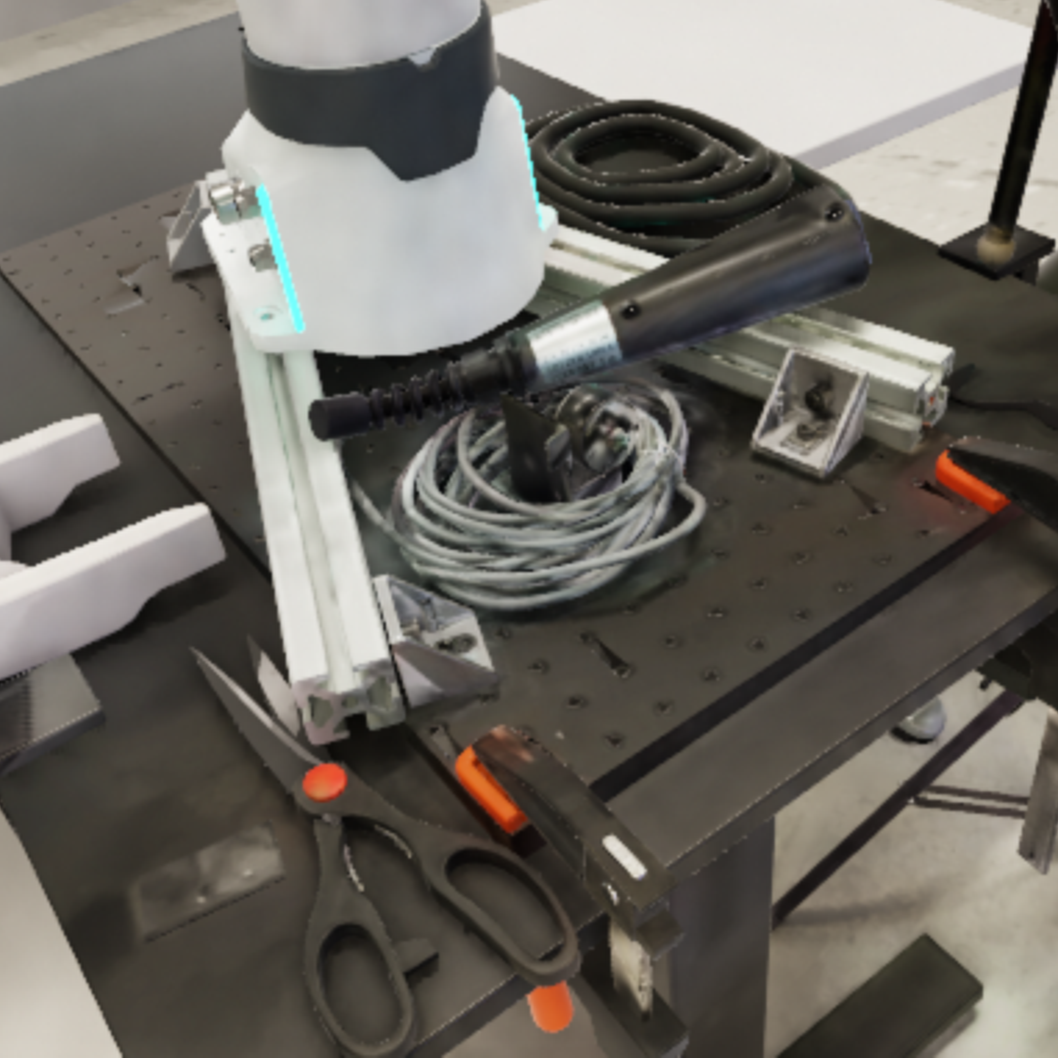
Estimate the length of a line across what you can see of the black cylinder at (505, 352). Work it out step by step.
Real size ≈ 27.0 cm
Edge pixels: (308, 420), (863, 229)
Size in pixels = sqrt((863 - 308)^2 + (420 - 229)^2) = 587 px
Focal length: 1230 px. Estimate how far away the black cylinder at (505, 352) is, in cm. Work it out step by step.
Distance from the camera = focal length * real size / size in pixels = 1230 * 27.0 / 587 = 56.6 cm
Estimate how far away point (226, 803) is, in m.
0.483
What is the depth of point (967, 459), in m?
0.556
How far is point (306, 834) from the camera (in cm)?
46.9
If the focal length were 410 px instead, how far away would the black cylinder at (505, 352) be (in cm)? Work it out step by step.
Distance from the camera = focal length * real size / size in pixels = 410 * 27.0 / 587 = 18.9 cm
